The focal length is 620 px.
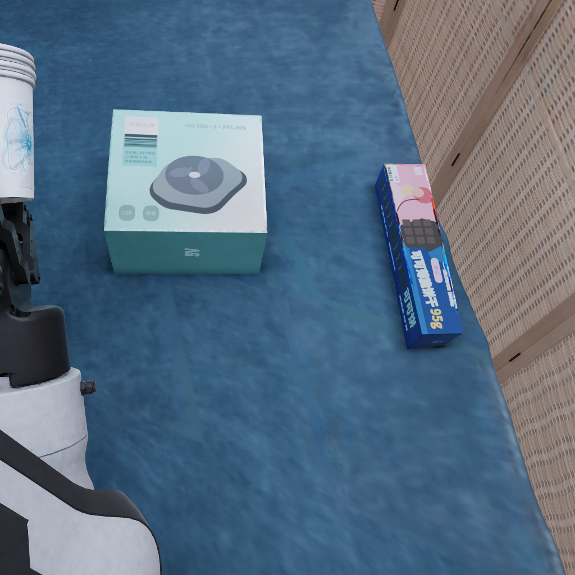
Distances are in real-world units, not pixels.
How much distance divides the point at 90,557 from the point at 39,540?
35 mm

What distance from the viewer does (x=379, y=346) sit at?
0.711m

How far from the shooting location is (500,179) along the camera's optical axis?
51.76 inches

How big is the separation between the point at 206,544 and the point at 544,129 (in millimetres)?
950

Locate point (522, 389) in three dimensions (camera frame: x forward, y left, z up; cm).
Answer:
(126.7, -47.9, -20.9)

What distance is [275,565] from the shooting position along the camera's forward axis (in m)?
0.596

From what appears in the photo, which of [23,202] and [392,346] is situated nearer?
[23,202]

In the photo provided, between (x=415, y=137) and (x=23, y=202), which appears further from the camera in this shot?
(x=415, y=137)

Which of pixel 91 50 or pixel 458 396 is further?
pixel 91 50

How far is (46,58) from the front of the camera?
0.833 metres

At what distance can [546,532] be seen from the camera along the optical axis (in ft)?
2.110

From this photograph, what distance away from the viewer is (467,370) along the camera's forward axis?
712 millimetres

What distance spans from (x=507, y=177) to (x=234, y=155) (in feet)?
2.597

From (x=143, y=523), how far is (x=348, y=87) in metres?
0.694

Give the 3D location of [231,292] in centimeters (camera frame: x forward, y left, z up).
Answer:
(71.7, 6.5, -0.6)

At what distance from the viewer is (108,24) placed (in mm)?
875

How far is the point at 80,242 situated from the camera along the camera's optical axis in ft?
2.360

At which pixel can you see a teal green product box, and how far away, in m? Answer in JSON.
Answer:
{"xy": [190, 222], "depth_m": 0.644}
